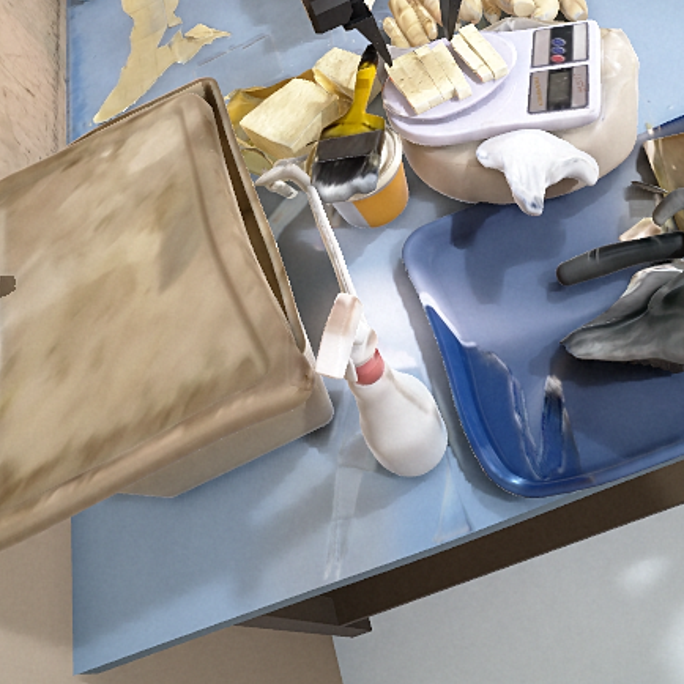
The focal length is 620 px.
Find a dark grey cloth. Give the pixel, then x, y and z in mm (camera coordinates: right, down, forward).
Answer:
(667, 328), at (251, -12, 485)

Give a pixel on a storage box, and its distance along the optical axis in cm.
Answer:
(95, 298), 56.4 cm

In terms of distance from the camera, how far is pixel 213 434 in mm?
462

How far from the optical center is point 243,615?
597mm

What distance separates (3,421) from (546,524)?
85.9 centimetres

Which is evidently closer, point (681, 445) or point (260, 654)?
point (681, 445)

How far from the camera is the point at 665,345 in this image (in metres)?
0.474

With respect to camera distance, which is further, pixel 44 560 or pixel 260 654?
pixel 260 654

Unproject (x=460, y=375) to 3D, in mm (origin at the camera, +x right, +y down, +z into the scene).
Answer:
(112, 30, 593)

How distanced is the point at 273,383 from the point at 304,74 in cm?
54.1

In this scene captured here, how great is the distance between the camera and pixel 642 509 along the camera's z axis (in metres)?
1.037

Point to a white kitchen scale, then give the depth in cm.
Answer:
[536, 74], 61.6 cm

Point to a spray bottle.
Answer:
[397, 420]

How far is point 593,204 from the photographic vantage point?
0.638 m

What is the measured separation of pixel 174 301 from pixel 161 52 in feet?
2.283

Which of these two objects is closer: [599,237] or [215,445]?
[215,445]

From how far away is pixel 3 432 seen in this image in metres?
0.526

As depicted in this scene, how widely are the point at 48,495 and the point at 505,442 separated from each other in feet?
1.234

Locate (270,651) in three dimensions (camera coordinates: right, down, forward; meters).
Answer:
(-0.112, 0.479, 1.031)

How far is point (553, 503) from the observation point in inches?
21.76

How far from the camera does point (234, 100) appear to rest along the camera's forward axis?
86.2 cm
